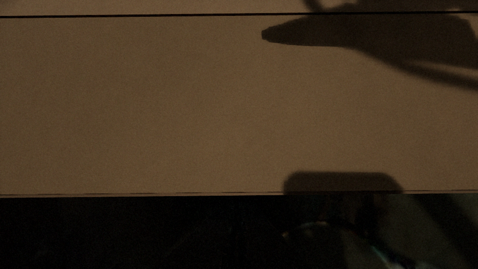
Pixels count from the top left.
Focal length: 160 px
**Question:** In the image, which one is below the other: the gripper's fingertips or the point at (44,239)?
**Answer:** The point at (44,239)

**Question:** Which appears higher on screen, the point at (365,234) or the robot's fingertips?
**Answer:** The robot's fingertips

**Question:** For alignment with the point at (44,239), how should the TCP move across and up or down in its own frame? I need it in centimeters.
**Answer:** 31.3 centimeters left, then 18.9 centimeters down

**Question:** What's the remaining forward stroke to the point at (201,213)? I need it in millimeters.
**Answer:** Approx. 138 millimeters

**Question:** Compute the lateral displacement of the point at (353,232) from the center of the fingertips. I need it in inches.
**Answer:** 8.1 inches right

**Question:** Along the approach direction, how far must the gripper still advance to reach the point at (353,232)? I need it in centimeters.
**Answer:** Approx. 12.5 centimeters

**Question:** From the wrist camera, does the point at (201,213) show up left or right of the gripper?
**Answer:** Left

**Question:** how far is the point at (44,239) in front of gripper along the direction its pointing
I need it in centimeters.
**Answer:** Approx. 8.7 centimeters

